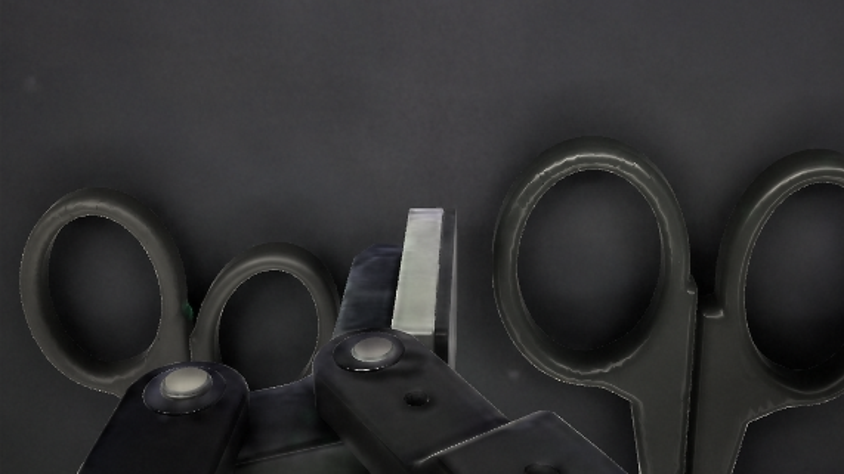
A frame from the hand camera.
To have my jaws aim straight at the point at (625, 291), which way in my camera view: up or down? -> down
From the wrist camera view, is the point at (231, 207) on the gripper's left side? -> yes
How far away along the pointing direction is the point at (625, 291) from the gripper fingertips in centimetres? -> 0.5 cm
